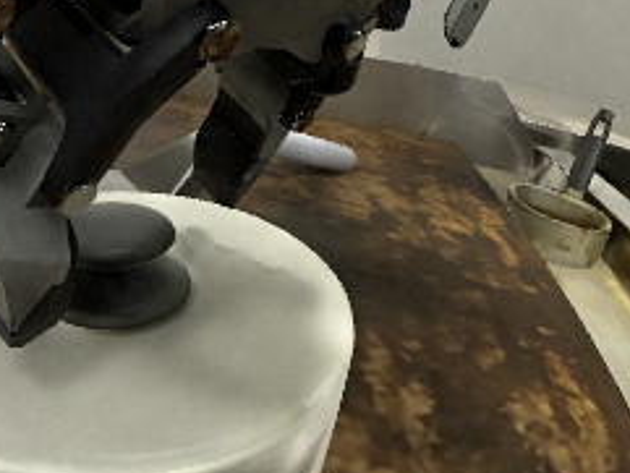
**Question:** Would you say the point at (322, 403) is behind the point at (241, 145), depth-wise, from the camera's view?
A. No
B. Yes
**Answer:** A. No

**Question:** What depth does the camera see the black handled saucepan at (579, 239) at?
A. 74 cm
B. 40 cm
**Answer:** B. 40 cm

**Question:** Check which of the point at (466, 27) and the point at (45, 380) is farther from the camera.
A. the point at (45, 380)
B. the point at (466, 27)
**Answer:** B. the point at (466, 27)

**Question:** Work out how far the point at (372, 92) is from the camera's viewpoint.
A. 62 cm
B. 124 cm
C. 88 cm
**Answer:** A. 62 cm

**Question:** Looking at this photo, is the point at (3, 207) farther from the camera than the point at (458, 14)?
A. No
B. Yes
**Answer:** A. No

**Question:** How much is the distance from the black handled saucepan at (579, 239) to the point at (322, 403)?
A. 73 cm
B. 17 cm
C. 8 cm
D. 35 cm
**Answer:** D. 35 cm

